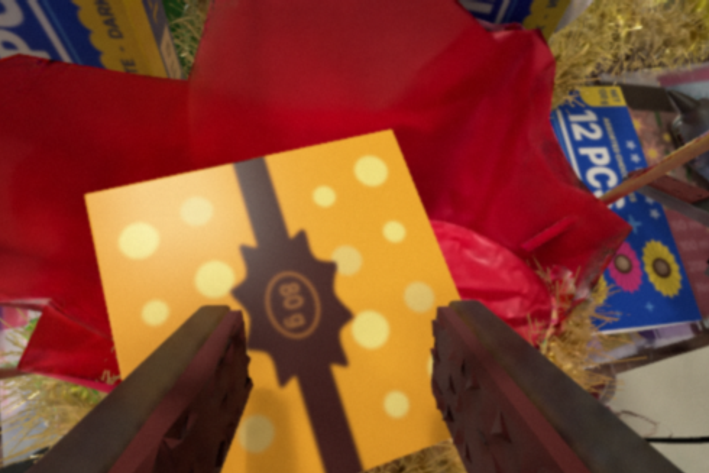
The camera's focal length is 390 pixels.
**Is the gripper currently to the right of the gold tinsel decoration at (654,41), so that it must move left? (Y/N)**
N

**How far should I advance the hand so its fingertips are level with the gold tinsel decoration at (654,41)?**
around 28.0 centimetres

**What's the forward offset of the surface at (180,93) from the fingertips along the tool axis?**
around 7.8 centimetres

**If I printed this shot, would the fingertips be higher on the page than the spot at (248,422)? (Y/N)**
Y

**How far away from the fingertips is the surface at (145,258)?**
around 5.6 centimetres

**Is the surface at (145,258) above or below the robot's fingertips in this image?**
above

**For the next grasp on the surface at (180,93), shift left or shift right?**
left

